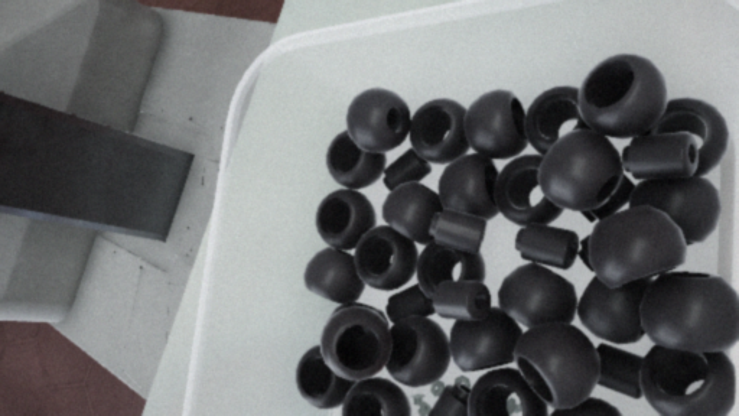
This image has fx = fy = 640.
Query: depth of the black ring at [331, 270]
(in inches) Reply in plain English.
Result: The distance from the camera to the black ring at [331, 270] comes out to 6.8 in.
Query: closer one? the small black cylinder at [684, 155] / the spot at [38, 231]
Reply in plain English.
Result: Between the small black cylinder at [684, 155] and the spot at [38, 231], the one that comes first in depth is the small black cylinder at [684, 155].
Query: what is distance of the spot at [202, 51] to the camera
(in inches) Reply in plain English.
Result: Relative to the camera, the spot at [202, 51] sits at a depth of 34.0 in.
Query: Can you tell me whether the spot at [61, 305] or the spot at [456, 107] is closer to the camera? Reply in plain English.
Result: In the comparison between the spot at [61, 305] and the spot at [456, 107], the closer to the camera is the spot at [456, 107].
Query: For this image, determine the depth of the spot at [677, 130]. (in inches) Reply in plain English.
Result: The camera is separated from the spot at [677, 130] by 5.6 in.
